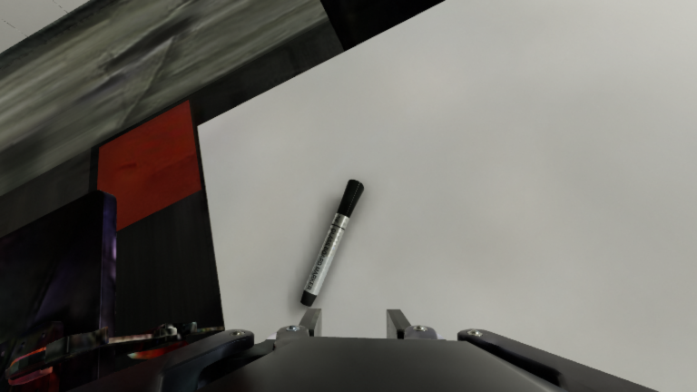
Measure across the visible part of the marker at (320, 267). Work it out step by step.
True span ≈ 9.8 cm
Opposite edges: (305, 305), (343, 215)
Span in the image = √((343 − 305)² + (305 − 215)²) = 98 px
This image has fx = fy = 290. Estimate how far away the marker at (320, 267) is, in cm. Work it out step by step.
Distance = focal length × true span ÷ span in the image = 290 × 9.8 ÷ 98 = 29.0 cm
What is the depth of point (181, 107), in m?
1.629
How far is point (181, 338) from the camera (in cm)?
34.4
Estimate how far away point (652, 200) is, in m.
0.253
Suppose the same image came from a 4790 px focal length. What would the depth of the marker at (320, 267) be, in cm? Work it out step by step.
Distance = focal length × true span ÷ span in the image = 4790 × 9.8 ÷ 98 = 479.0 cm
